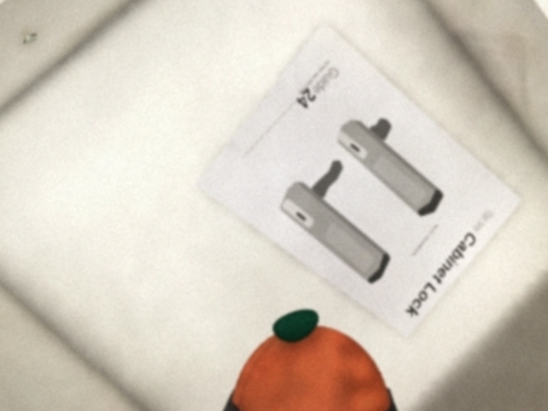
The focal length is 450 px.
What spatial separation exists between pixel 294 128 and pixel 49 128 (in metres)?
0.168

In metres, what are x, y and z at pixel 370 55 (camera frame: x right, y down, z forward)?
(0.075, -0.116, 0.333)

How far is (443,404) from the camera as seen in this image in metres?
0.366

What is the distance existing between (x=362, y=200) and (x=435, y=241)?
0.070 metres

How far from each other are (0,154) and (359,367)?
0.289 m

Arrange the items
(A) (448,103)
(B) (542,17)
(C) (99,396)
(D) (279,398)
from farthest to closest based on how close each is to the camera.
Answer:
(A) (448,103)
(C) (99,396)
(B) (542,17)
(D) (279,398)

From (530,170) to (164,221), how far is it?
0.297m

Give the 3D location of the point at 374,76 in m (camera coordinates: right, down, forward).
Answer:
(0.078, -0.099, 0.331)

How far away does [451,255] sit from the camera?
35.1cm

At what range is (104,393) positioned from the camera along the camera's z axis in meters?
0.324

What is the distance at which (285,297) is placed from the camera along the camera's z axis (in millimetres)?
345

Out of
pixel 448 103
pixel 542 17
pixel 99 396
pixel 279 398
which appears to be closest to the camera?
pixel 279 398

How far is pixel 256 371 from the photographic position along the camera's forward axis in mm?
147

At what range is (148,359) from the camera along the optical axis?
1.119 ft

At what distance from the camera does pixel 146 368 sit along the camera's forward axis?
342 millimetres

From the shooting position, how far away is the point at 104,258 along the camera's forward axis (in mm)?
331

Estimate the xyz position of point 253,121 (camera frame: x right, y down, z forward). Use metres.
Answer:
(-0.014, -0.062, 0.327)

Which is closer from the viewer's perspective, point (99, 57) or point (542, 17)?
point (542, 17)

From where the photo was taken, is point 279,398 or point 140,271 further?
point 140,271

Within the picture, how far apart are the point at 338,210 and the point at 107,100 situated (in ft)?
0.602

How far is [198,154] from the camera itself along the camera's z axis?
1.082 ft

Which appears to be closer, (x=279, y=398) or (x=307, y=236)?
(x=279, y=398)

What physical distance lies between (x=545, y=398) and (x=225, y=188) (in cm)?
32.9
